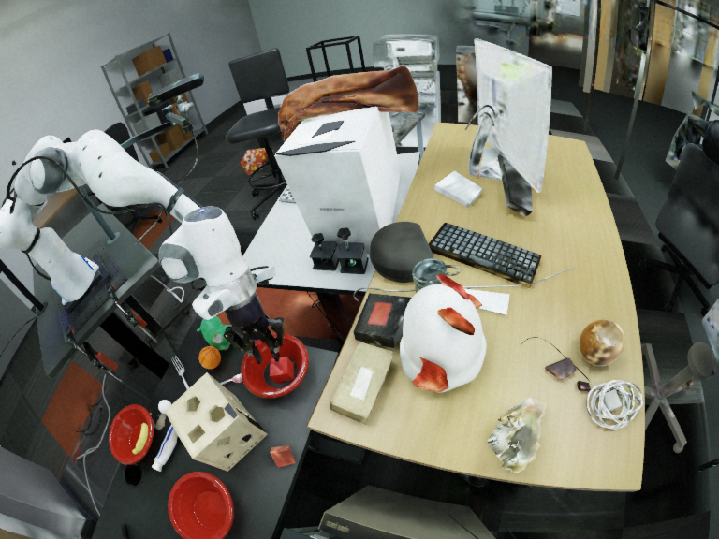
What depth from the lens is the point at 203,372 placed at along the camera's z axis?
2.627ft

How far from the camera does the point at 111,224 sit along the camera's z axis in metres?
1.111

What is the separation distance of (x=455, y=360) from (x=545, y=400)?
247 millimetres

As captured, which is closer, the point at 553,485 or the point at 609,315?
the point at 553,485

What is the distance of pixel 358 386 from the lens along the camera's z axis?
65.1 cm

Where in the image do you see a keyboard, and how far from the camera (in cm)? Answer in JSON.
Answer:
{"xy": [447, 238], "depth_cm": 92.7}

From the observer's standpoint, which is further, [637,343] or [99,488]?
[99,488]

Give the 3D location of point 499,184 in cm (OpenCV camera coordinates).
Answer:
(52.3, -31.6, 110.8)

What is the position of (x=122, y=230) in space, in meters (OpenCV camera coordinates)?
(-0.944, -0.154, 1.045)

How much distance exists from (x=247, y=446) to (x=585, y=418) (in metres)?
0.752

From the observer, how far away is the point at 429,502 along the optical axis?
38.71 inches

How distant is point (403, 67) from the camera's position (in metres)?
0.983

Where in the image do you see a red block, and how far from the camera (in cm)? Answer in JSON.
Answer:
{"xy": [286, 369], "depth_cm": 72.5}

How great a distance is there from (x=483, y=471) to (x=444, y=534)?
24.9 cm

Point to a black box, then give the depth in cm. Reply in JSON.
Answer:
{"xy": [380, 327], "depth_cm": 73.3}

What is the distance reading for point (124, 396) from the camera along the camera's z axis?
1558mm

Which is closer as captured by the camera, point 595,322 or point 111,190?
point 111,190

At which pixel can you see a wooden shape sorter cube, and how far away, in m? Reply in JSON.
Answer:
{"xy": [212, 437], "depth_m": 0.535}

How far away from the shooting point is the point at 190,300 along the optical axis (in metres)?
2.024

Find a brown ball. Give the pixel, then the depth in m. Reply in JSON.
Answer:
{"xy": [608, 338], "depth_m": 0.554}

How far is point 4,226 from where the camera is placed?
18.54 inches

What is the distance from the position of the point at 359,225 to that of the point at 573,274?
67.7 centimetres
